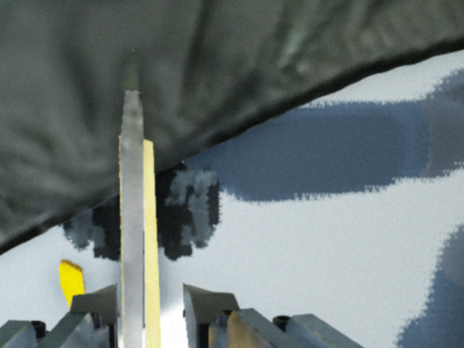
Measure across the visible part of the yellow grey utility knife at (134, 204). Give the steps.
True span ≈ 1.3 cm
Opposite edges: (119, 205), (155, 204)
Span in the image = √((155 − 119)² + (205 − 204)²) = 36 px
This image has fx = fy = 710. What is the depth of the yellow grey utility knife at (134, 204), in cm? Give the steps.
Distance = focal length × true span / span in the image = 710 × 1.3 / 36 = 25.6 cm
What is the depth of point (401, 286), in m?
0.272
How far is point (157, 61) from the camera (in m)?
0.248
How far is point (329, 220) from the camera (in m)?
0.266
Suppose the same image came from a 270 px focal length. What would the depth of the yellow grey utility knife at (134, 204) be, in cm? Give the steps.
Distance = focal length × true span / span in the image = 270 × 1.3 / 36 = 9.8 cm
